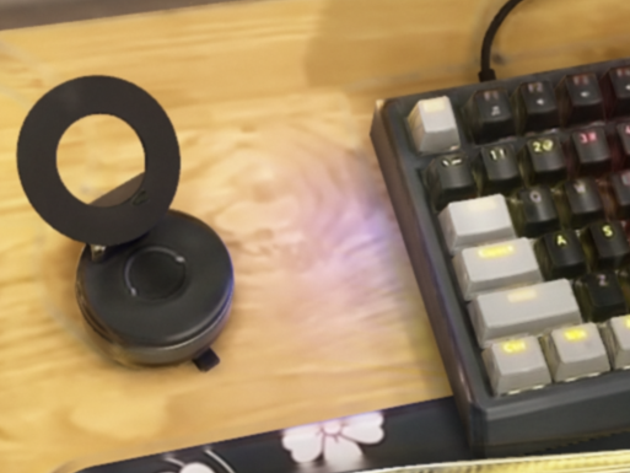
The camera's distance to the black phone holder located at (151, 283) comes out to 581 millimetres.
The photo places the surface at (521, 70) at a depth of 672 millimetres.
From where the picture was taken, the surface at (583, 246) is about 601 millimetres away.
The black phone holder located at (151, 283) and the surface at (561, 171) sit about 166 millimetres from each other.
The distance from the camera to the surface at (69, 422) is 578 millimetres.
